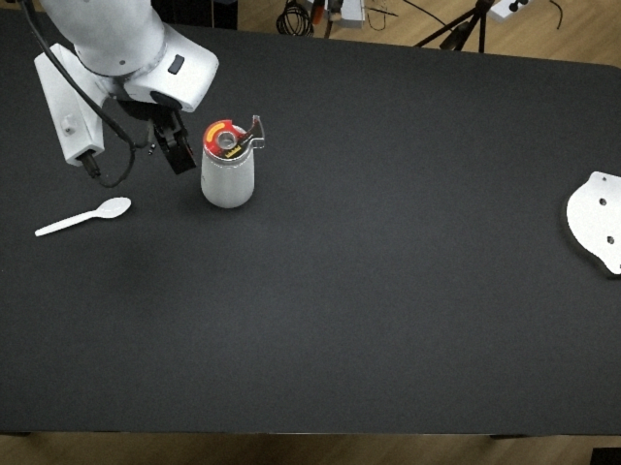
The spot at (291, 430) vs the black tripod stand at (479, 9), which is nearer the lens? Return JSON.
Answer: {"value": "spot at (291, 430)"}
The clear tape dispenser at (245, 141) vs the spot at (341, 174), which is nearer the lens? Return JSON.
Answer: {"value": "clear tape dispenser at (245, 141)"}
Estimate the camera's range to the white plastic spoon at (122, 203). [metres] No need to be exact. Return JSON.
Answer: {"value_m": 0.89}
